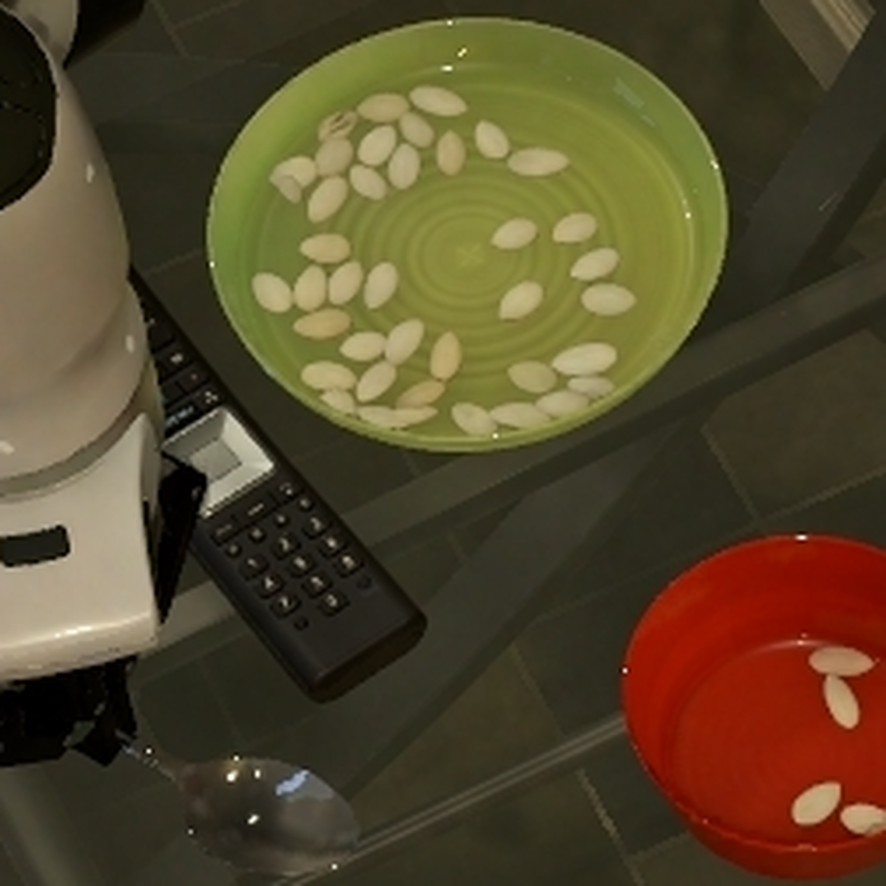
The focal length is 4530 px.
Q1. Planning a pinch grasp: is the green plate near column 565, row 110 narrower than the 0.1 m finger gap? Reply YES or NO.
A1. NO

